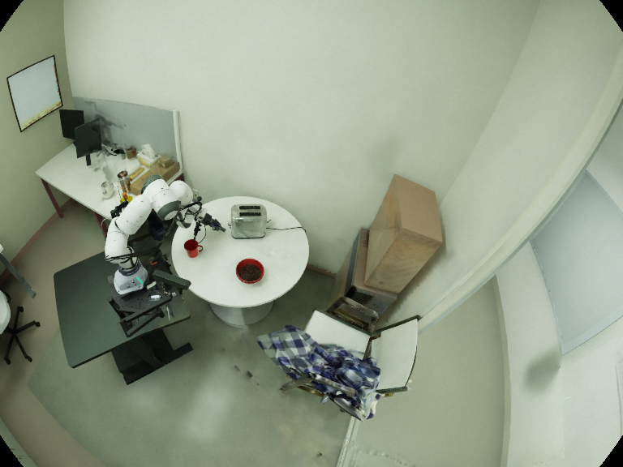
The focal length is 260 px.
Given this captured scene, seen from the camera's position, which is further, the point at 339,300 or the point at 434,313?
the point at 339,300

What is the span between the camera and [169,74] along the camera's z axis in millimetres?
1437

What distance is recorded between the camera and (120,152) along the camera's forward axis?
2020mm

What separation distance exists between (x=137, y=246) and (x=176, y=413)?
124.6 cm

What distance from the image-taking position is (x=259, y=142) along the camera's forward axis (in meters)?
1.688

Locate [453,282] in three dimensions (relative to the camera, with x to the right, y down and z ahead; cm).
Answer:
(70.2, 24.2, 111.1)

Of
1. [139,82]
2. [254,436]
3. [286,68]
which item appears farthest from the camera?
[139,82]

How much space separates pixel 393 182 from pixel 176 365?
2.061 meters

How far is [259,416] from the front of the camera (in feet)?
4.959

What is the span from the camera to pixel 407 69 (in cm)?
110.3

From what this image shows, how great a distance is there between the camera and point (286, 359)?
1357mm

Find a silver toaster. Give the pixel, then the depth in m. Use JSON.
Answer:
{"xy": [255, 218], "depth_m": 1.537}

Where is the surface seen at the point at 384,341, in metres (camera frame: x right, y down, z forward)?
(0.443, 0.661, 1.423)

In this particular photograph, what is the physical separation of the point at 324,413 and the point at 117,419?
163.0cm

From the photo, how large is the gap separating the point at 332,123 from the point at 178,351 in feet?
6.574

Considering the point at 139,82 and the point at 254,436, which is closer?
the point at 254,436

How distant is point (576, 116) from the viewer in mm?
458

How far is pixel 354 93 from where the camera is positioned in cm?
129.1

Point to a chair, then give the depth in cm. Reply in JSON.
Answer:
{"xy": [393, 362], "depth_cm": 123.9}
